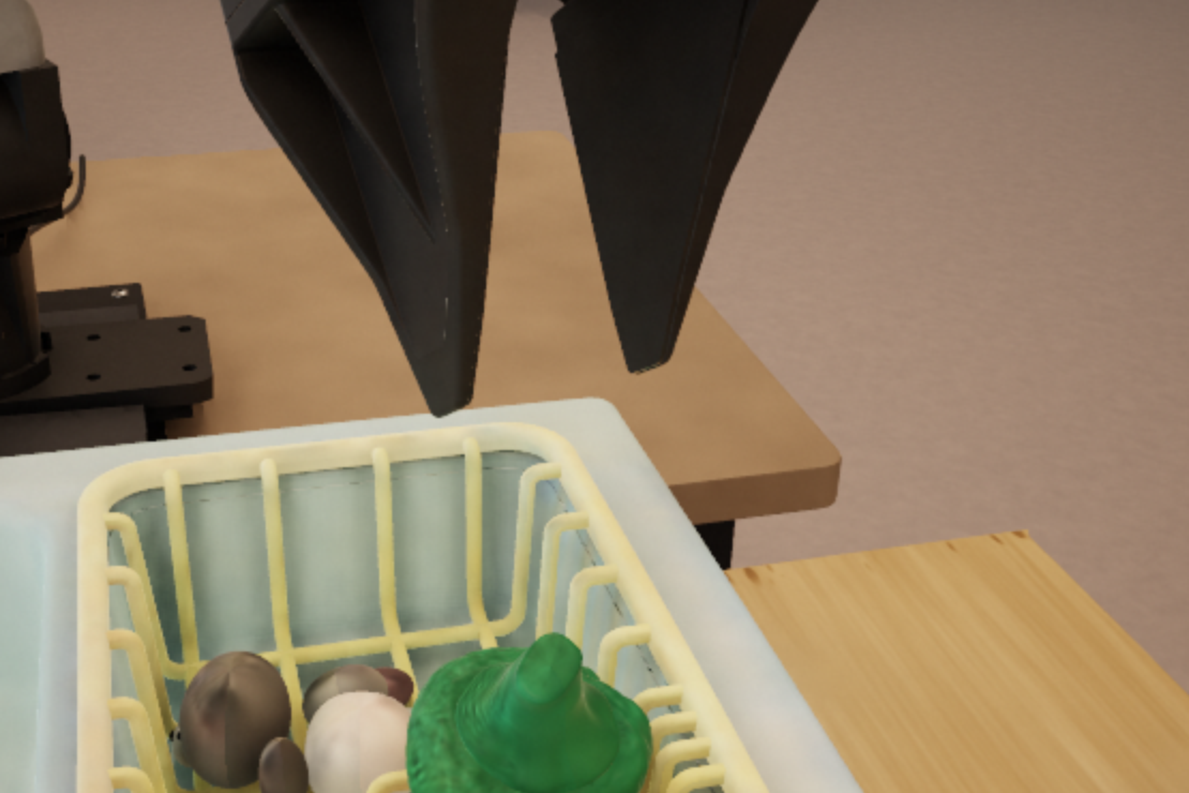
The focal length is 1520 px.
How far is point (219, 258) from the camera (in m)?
0.840
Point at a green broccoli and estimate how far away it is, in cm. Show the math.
Position in the image: (472, 740)
Endpoints: (404, 755), (646, 718)
Span in the image = sqrt((646 - 404)**2 + (755 - 718)**2) = 245 px
Actual span ~ 5.0 cm
Distance = focal length * actual span / span in the image = 1520 * 5.0 / 245 = 31.0 cm
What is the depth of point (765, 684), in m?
0.338
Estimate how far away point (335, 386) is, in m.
0.704
